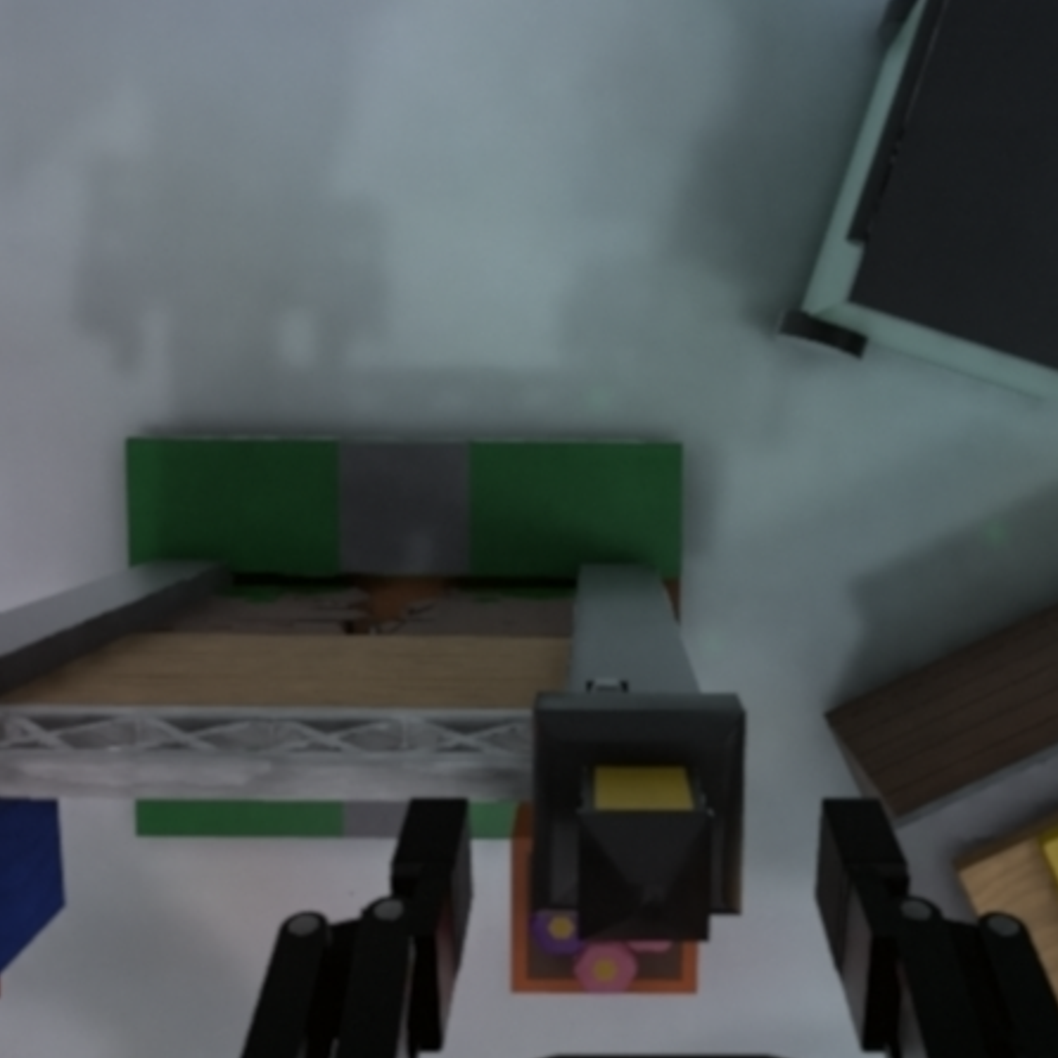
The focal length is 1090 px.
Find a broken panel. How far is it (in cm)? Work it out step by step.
Position in the image: (307, 620)
Endpoints: (177, 610), (374, 610)
Apparent size = 374 − 177 = 197 px
Real size ≈ 6.0 cm
Depth = focal length × real size ÷ apparent size = 1090 × 6.0 ÷ 197 = 33.2 cm
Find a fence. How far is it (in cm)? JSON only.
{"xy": [304, 534], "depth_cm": 37.3}
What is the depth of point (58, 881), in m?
0.239
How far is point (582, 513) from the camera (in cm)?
37.3
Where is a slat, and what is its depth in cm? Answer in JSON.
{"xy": [181, 670], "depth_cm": 25.9}
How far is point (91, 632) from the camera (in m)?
0.273
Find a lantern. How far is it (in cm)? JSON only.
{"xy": [629, 833], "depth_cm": 15.2}
